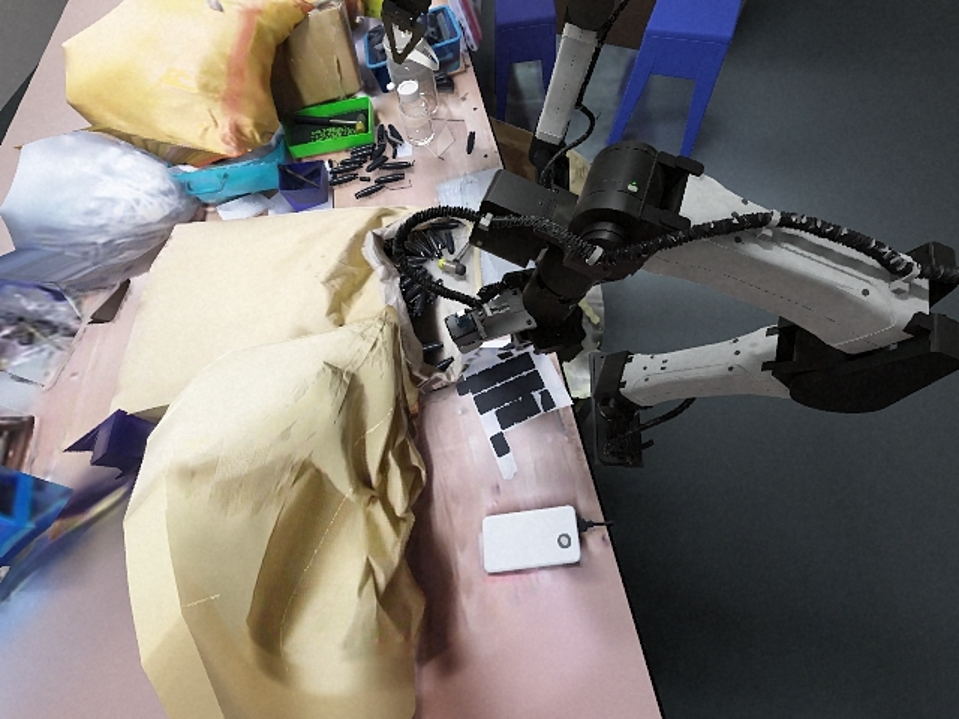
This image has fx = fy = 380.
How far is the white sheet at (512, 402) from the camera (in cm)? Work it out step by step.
Real size ≈ 16.6 cm
Edge pixels: (481, 419), (559, 377)
Size in pixels = √((559 - 481)² + (419 - 377)²) = 89 px
Depth = focal length × real size / size in pixels = 380 × 16.6 / 89 = 70.9 cm
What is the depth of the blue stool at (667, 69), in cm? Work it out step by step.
Real size ≈ 31.5 cm
Edge pixels: (637, 59), (714, 85)
Size in pixels = √((714 - 637)² + (85 - 59)²) = 81 px
Depth = focal length × real size / size in pixels = 380 × 31.5 / 81 = 147.8 cm
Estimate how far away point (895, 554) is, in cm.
108.5
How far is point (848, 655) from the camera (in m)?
1.013
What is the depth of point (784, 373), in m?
0.340
